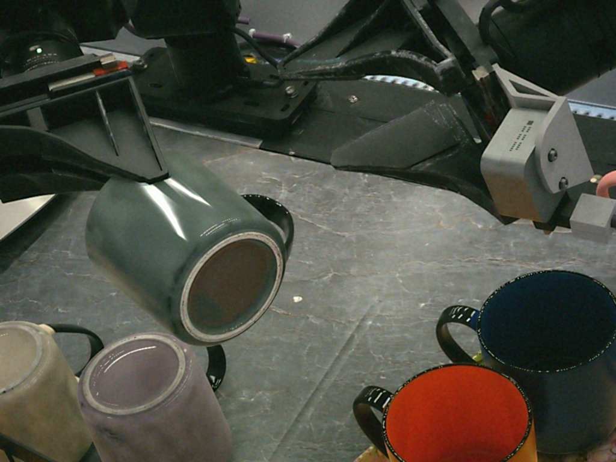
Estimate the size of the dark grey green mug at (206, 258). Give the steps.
Real size ≈ 11.9 cm
Edge pixels: (94, 199), (276, 296)
Size in the image = √((276 - 94)² + (296 - 199)²) = 206 px
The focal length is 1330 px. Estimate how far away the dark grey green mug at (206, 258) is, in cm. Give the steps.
Depth = focal length · real size / size in the image = 1330 · 11.9 / 206 = 76.8 cm
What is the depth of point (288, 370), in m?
0.972
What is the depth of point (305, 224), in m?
1.091
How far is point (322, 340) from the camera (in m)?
0.988
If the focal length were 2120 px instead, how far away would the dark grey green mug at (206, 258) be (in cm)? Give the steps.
Depth = focal length · real size / size in the image = 2120 · 11.9 / 206 = 122.5 cm
